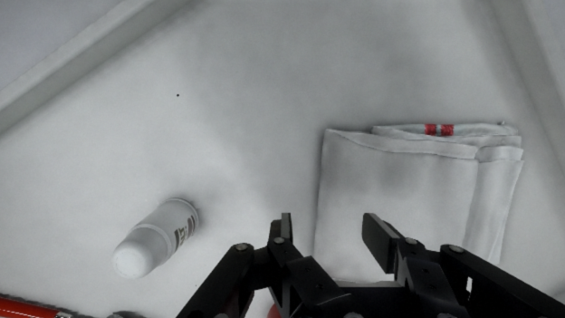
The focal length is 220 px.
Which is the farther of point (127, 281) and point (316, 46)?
point (127, 281)

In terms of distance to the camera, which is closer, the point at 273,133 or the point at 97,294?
the point at 273,133

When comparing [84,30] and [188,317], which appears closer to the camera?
[188,317]

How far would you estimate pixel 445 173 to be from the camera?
0.200 m

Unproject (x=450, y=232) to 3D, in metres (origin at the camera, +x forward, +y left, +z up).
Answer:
(0.209, -0.159, -0.069)

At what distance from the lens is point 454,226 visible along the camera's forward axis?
0.208 m

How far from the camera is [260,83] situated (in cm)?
20.0

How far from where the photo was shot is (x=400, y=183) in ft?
0.666

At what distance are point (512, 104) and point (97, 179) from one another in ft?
1.294

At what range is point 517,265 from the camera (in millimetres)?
225

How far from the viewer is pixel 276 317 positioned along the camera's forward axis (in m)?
0.208

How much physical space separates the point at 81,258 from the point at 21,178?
97mm

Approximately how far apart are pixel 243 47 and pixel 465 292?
0.222 meters

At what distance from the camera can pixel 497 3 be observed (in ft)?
0.587

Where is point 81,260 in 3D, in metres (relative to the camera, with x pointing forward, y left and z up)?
(0.229, 0.207, -0.105)

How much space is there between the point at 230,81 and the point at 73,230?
218mm

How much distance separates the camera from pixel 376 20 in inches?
7.50
